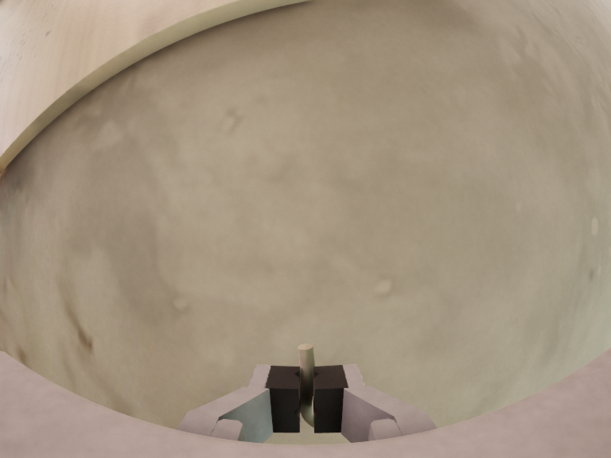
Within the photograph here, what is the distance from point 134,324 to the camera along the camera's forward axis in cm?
13.7

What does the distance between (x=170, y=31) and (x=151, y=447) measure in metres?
0.209

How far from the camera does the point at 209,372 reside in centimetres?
13.6

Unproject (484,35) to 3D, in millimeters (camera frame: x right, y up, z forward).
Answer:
(149, 161, 141)

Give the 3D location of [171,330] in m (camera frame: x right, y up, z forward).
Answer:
(-0.081, -0.061, 0.137)

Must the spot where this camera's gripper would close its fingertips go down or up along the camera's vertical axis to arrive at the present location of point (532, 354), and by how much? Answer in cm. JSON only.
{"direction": "down", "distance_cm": 4.5}

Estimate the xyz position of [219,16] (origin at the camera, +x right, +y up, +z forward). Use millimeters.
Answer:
(-59, 146, 132)

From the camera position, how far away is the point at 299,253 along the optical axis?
5.41 inches

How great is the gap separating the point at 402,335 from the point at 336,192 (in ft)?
0.296

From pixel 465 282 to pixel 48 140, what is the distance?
1.101 feet

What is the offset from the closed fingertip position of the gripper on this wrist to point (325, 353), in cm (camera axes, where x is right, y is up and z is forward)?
(1.1, -1.6, 5.4)

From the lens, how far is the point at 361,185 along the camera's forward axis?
0.453 ft

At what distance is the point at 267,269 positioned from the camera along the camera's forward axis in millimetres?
137

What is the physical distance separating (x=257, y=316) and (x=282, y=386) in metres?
0.075

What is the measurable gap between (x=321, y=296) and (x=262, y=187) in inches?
2.60

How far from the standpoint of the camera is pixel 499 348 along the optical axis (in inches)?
5.34

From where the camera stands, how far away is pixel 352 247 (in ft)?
0.451

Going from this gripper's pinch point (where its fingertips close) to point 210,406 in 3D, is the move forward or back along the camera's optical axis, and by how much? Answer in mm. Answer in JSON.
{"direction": "back", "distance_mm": 31}

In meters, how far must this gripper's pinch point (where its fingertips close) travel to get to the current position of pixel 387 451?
0.058

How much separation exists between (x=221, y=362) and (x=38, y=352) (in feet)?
0.678

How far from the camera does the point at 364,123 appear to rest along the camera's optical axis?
0.456 feet

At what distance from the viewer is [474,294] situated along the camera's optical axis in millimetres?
137
